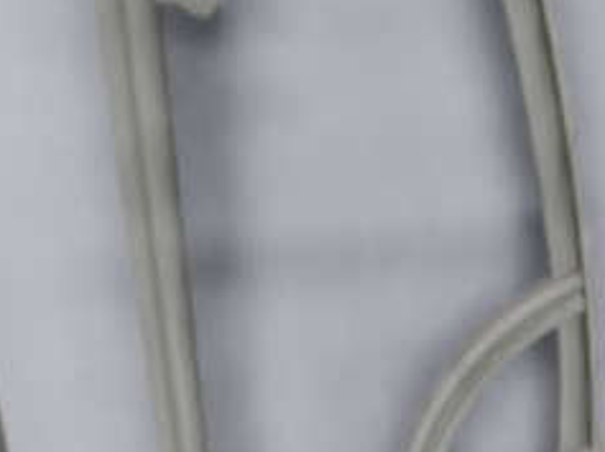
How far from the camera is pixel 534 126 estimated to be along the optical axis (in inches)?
4.34

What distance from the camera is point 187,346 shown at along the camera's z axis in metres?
0.125

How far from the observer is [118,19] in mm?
106

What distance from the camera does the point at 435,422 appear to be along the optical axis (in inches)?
5.06

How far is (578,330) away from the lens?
0.402 ft

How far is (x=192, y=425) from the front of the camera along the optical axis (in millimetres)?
130

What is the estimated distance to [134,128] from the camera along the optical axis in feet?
0.368
